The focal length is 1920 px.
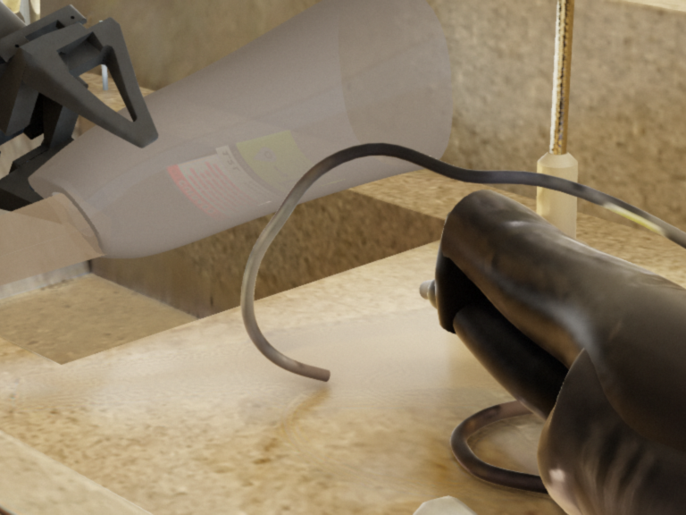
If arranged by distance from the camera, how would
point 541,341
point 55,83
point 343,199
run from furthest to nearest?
point 343,199 > point 55,83 > point 541,341

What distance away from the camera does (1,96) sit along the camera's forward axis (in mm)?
1120

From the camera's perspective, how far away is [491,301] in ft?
2.987

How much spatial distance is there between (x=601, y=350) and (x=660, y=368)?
0.042 m

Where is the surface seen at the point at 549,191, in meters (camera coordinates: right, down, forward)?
(0.122, -0.039, 1.138)

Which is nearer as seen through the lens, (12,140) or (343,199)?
(343,199)

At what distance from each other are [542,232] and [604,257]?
0.177 ft

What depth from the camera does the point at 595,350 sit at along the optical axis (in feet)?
2.559

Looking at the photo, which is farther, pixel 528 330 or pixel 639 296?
pixel 528 330

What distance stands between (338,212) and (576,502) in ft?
1.818

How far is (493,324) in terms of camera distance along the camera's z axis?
0.916 m

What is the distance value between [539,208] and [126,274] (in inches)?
18.96

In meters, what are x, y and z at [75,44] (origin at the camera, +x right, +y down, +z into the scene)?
(-0.154, -0.123, 1.105)

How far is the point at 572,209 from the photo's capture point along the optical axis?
1.144 m

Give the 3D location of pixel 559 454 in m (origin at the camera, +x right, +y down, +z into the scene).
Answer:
(0.088, 0.080, 0.779)

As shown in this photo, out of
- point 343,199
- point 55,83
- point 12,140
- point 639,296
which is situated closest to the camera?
point 639,296

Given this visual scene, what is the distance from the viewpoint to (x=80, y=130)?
5.012 ft

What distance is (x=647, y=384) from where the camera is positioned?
0.740m

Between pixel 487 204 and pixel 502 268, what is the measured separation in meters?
0.047

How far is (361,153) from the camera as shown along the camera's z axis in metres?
0.924

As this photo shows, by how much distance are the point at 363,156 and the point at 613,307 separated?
183 millimetres

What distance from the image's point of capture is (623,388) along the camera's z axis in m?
0.752

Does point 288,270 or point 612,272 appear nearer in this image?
point 612,272
